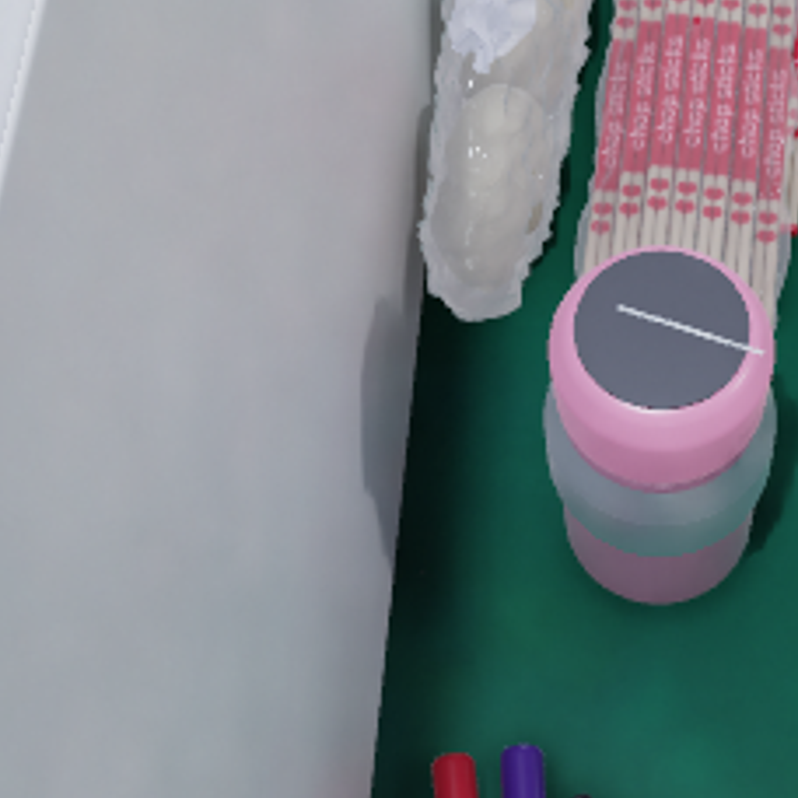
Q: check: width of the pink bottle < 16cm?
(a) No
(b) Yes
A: b
